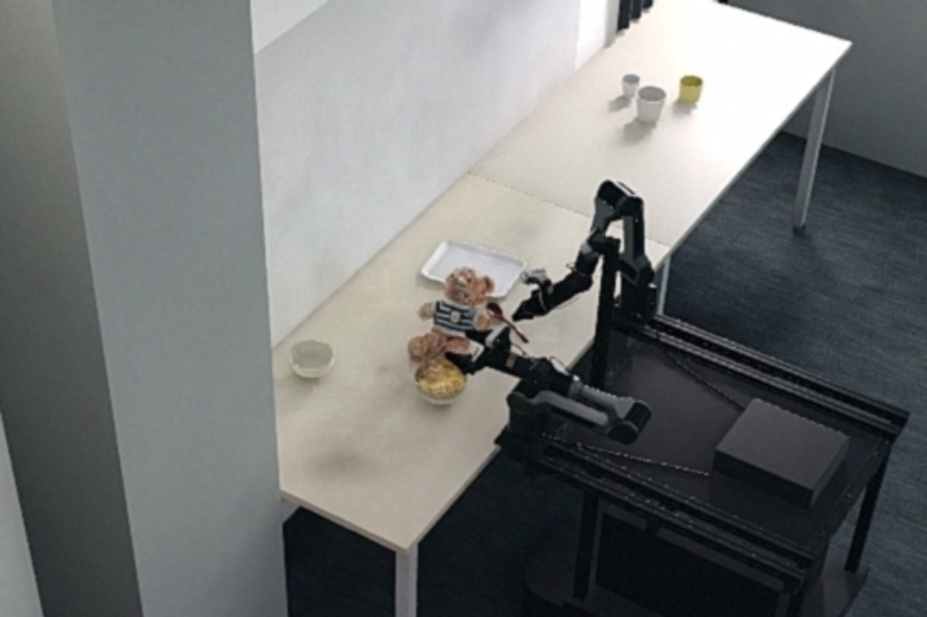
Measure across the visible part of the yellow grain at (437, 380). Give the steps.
Real size ≈ 12.3 cm
Edge pixels: (416, 380), (463, 380)
Apparent size = 463 − 416 = 47 px
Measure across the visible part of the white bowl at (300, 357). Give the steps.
Real size ≈ 11.5 cm
Edge pixels: (289, 358), (333, 358)
Apparent size = 333 − 289 = 44 px
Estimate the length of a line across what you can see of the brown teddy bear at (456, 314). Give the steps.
Real size ≈ 29.5 cm
Edge pixels: (417, 361), (488, 277)
Apparent size = √((488 − 417)² + (361 − 277)²) = 110 px
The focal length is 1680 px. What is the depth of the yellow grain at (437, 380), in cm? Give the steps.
Depth = focal length × real size ÷ apparent size = 1680 × 12.3 ÷ 47 = 439.7 cm
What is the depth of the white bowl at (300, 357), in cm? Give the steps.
Depth = focal length × real size ÷ apparent size = 1680 × 11.5 ÷ 44 = 439.1 cm
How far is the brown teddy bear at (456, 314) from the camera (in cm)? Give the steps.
Depth = focal length × real size ÷ apparent size = 1680 × 29.5 ÷ 110 = 450.5 cm
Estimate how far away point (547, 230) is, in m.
4.924
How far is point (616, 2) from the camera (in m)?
5.664
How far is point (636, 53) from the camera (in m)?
5.667
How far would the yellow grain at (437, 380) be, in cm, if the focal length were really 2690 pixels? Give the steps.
Depth = focal length × real size ÷ apparent size = 2690 × 12.3 ÷ 47 = 704.0 cm
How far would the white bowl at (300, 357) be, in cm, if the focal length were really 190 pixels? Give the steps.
Depth = focal length × real size ÷ apparent size = 190 × 11.5 ÷ 44 = 49.7 cm
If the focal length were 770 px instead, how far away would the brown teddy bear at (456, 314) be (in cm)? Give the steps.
Depth = focal length × real size ÷ apparent size = 770 × 29.5 ÷ 110 = 206.5 cm
